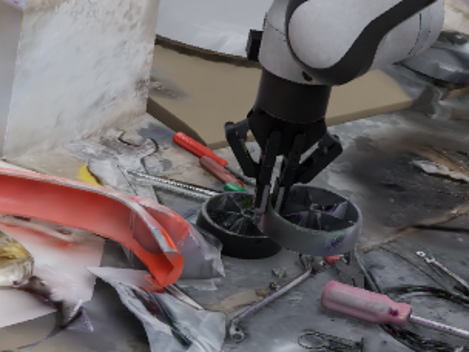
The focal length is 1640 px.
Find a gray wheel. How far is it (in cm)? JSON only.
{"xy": [340, 226], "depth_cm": 178.2}
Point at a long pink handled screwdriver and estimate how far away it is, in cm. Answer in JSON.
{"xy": [377, 311], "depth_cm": 189.5}
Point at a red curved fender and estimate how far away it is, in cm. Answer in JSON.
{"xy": [13, 193], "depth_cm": 190.4}
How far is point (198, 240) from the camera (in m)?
1.874
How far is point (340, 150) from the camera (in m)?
1.742
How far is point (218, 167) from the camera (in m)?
2.124
